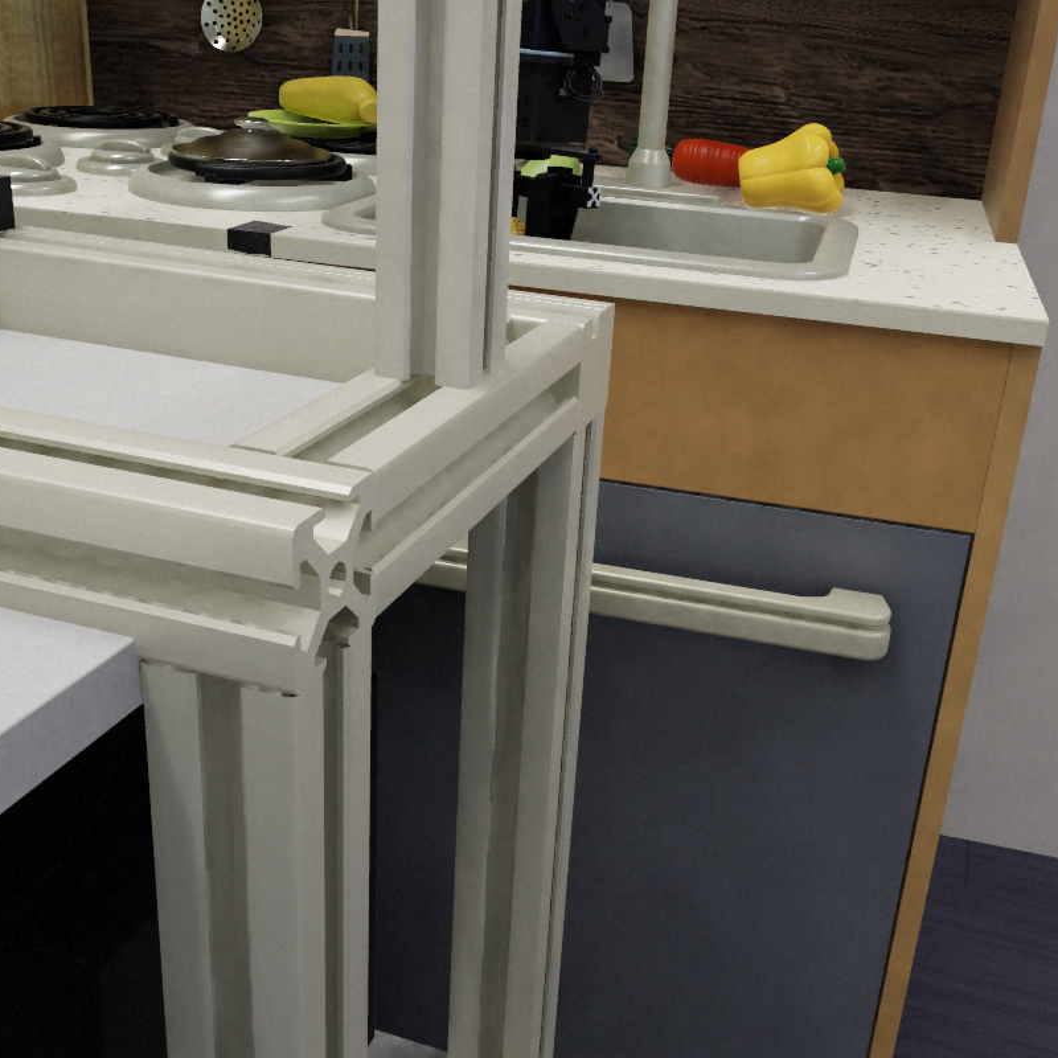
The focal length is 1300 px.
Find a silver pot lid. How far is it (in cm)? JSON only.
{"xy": [265, 142], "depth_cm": 72.4}
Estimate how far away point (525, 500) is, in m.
0.49
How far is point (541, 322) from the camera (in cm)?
44.9
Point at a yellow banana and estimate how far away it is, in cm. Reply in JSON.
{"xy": [337, 101], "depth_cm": 88.8}
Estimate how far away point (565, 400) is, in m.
0.45
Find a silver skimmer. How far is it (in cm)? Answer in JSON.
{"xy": [209, 31], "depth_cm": 98.0}
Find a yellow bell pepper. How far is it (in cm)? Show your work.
Location: (767, 172)
Endpoints: (738, 163), (845, 170)
Size in the image = √((845 - 738)² + (170 - 163)²) = 107 px
Actual size ≈ 6.4 cm
Distance = focal length × actual size / size in the image = 1300 × 6.4 / 107 = 77.8 cm
